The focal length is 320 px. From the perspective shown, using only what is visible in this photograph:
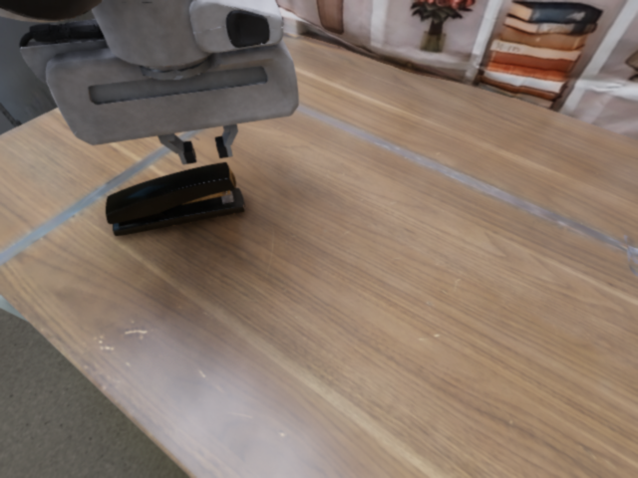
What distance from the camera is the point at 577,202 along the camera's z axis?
0.453m

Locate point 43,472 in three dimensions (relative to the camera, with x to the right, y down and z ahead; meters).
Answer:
(-0.807, 0.685, 0.942)

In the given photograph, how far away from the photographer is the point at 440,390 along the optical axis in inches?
11.99

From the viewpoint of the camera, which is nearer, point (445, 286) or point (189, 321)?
point (189, 321)

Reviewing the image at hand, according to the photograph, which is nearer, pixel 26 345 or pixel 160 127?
pixel 160 127

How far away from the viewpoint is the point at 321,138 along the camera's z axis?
0.507 metres

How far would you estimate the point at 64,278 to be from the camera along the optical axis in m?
0.353

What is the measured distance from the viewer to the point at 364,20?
59.8 centimetres

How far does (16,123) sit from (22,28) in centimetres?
39.7

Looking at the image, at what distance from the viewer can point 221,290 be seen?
0.353 meters

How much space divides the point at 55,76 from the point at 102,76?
0.100ft

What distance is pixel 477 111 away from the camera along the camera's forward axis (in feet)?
1.869

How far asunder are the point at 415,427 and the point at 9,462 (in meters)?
1.300

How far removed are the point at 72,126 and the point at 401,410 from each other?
1.240 feet

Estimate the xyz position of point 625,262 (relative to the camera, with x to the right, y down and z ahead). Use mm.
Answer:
(380, 29, 398)

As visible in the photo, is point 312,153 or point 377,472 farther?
point 312,153

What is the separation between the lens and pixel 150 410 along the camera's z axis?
0.285m
